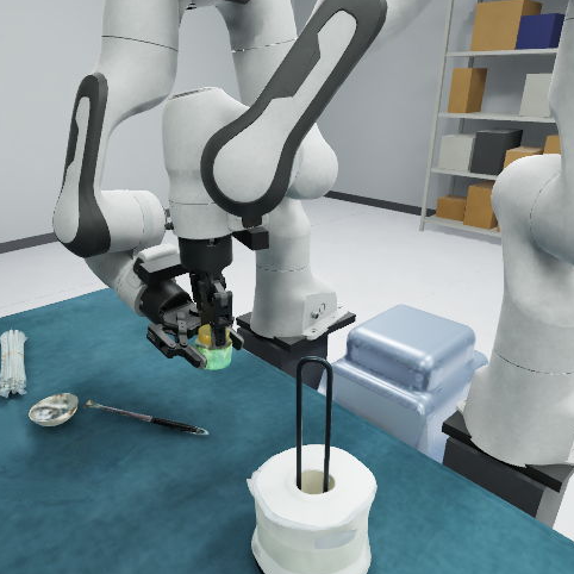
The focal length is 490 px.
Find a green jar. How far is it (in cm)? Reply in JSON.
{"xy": [216, 356], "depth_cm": 74.5}
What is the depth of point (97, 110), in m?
0.680
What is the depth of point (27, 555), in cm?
56.3
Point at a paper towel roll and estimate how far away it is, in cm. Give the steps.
Location: (334, 526)
Edge pixels: (256, 521), (367, 521)
Span in the image = 367 − 256 = 111 px
Physical span ≈ 11.6 cm
Depth = focal length × physical span / span in the image = 490 × 11.6 / 111 = 51.2 cm
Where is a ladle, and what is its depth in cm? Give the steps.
Location: (68, 403)
Edge pixels: (31, 418), (78, 402)
Span in the image = √((78 − 31)² + (418 − 402)²) = 50 px
Physical span ≈ 7.4 cm
Depth = focal length × physical span / span in the image = 490 × 7.4 / 50 = 72.5 cm
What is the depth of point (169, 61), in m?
0.716
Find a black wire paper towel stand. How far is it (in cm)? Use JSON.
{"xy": [299, 444], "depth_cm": 49.4}
